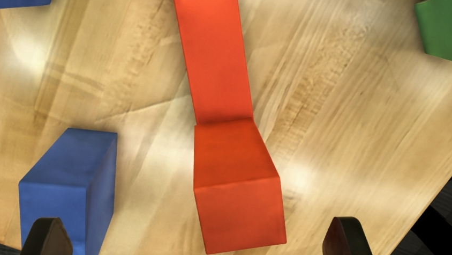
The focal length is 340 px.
By how much, and which way, is the upright red block at (241,165) off to the side of the gripper (centimeters)?

1.9 centimetres right

How far to the left or right of where the gripper is pointing is the surface at (225,131) (centimeters)?

1.5 centimetres right

Would the hand remain short of the surface at (444,132) following a 20 centimetres forward move along its axis? Reply YES or NO.

NO

How far ahead of your fingertips is the upright red block at (241,165), counting only the way the gripper faces (centimeters)?

roughly 3.1 centimetres

The surface at (158,235) closer than 30 centimetres to the fingertips? Reply YES or NO.

YES

Distance from the jaw tips to the surface at (225,131) along the approach axis (centimeters)?

roughly 7.0 centimetres

